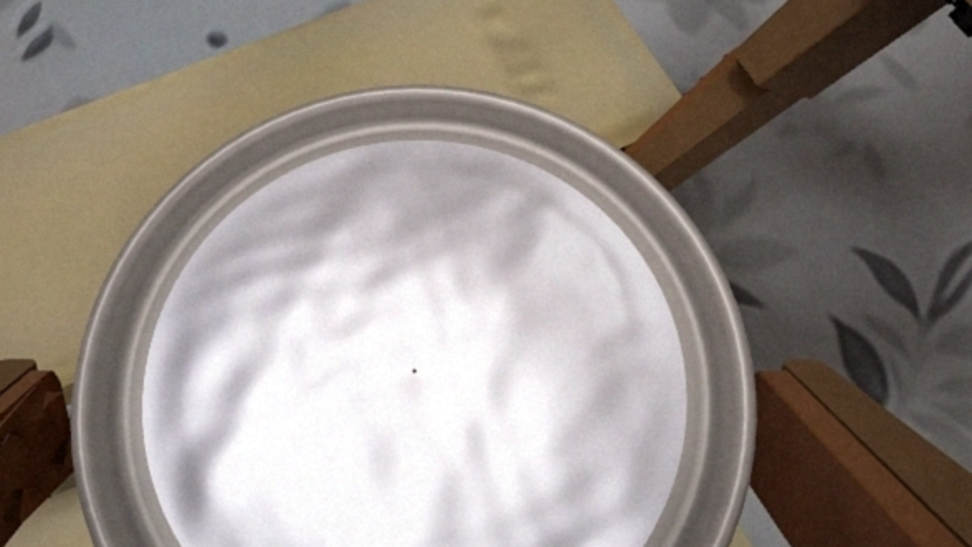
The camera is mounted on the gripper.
point (52, 526) left/right from fingers (cm): left by 7.8
gripper advance to level with point (523, 133) (cm): 1.0
tool tip to point (756, 0) along axis (cm): 25.9
offset from gripper axis to point (523, 133) (cm): right by 1.2, then up by 2.9
forward reach from the gripper tips to point (52, 526) (cm): 4.8
horizontal and vertical gripper correction for point (756, 0) (cm): right by 13.8, then up by 5.0
